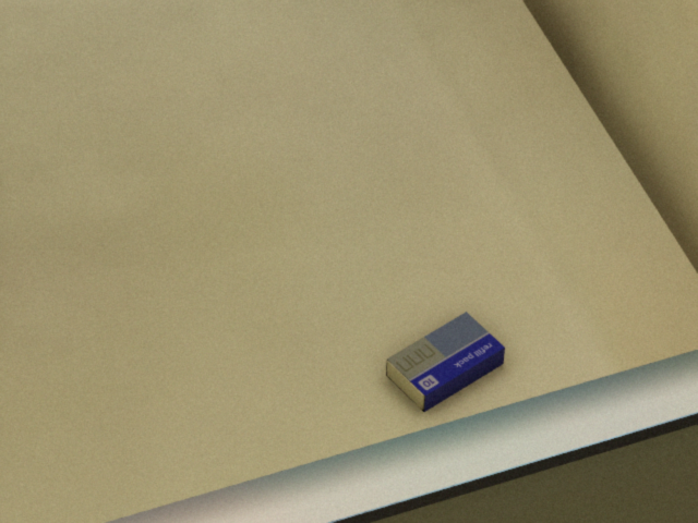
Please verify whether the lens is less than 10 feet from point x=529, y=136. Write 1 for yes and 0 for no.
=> 1
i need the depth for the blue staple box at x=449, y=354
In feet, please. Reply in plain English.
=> From the look of it, the blue staple box at x=449, y=354 is 4.7 feet from the camera.
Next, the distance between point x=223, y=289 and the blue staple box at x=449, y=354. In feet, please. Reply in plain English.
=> The segment joining point x=223, y=289 and the blue staple box at x=449, y=354 has a length of 0.4 feet.
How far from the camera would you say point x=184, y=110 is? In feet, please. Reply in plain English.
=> The distance between the camera and point x=184, y=110 comes out to 5.2 feet.
